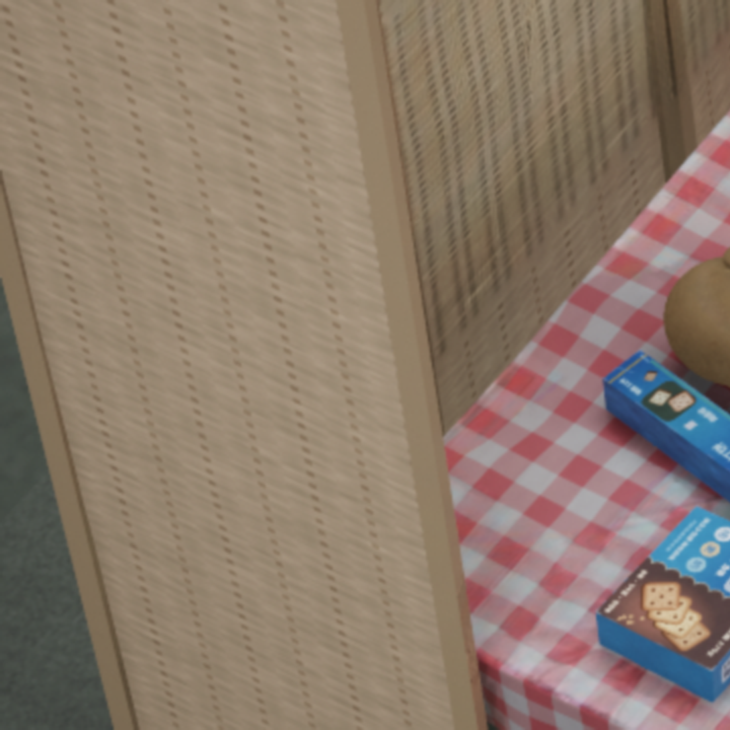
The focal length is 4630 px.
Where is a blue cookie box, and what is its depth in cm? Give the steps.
Pixel: (718, 445)
Edge pixels: (675, 460), (716, 405)
Span in pixels = √((716 − 675)² + (460 − 405)²) = 69 px
True span ≈ 6.7 cm
Distance = focal length × true span / span in pixels = 4630 × 6.7 / 69 = 449.6 cm
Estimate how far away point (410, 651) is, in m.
4.41
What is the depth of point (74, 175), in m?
4.16
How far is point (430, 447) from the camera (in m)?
4.13
